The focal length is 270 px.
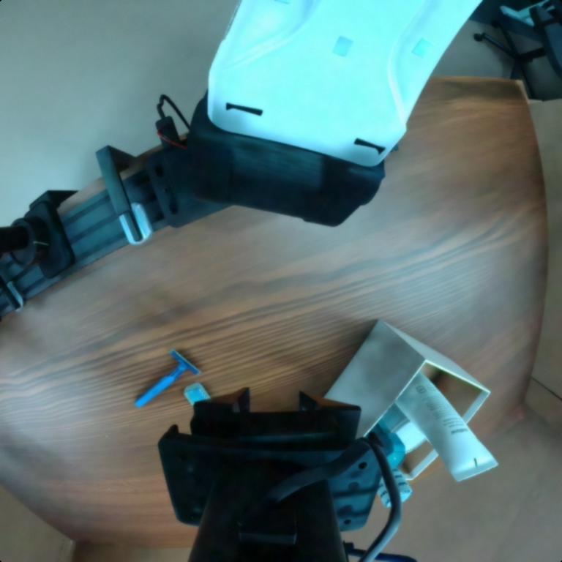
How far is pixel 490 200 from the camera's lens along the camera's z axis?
1.035 feet

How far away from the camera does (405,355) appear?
262mm

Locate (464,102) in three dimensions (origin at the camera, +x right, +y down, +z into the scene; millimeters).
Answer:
(260, -253, 267)

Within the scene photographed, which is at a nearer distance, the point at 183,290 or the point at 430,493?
the point at 183,290

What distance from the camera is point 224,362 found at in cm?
31.3

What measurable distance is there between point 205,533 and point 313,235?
0.886 ft

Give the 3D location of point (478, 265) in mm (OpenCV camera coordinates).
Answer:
(303, -23, 342)

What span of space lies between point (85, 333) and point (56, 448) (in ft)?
0.99

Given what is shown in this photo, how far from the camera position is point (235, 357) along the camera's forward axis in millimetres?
314

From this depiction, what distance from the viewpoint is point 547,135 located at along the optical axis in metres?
0.27

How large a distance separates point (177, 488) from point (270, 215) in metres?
0.25

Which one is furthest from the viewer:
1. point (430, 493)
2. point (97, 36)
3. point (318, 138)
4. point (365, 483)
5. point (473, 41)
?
point (473, 41)

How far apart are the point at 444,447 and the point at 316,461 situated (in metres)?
0.17

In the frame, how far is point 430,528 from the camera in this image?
0.37 m

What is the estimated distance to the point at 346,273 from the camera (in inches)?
12.08

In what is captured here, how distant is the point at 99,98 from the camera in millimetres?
741

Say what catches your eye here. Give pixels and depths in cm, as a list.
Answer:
- blue razor (148,394): 29.5 cm

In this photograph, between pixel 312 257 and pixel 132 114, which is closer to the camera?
pixel 312 257
